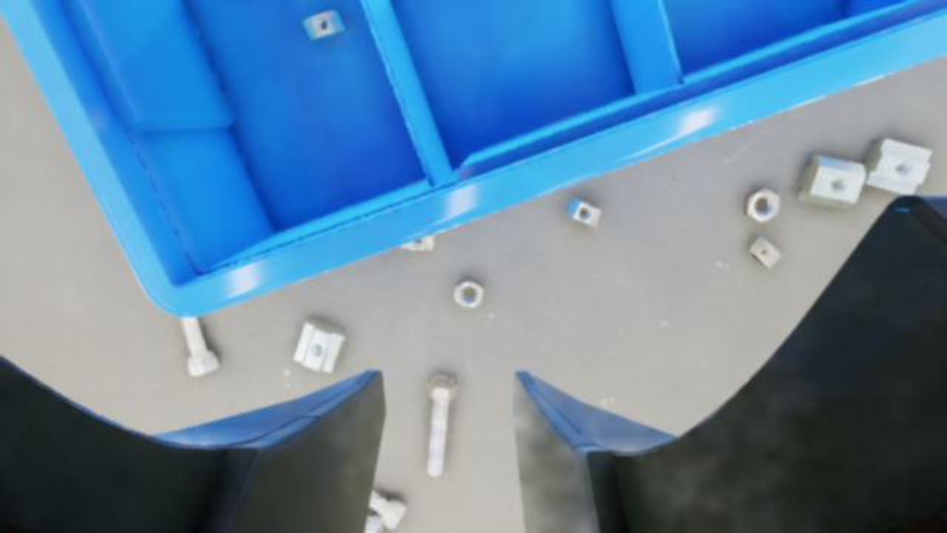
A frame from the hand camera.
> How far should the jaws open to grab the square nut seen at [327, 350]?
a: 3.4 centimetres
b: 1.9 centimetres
b
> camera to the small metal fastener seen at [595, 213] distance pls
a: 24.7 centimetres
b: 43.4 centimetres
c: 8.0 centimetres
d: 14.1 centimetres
a
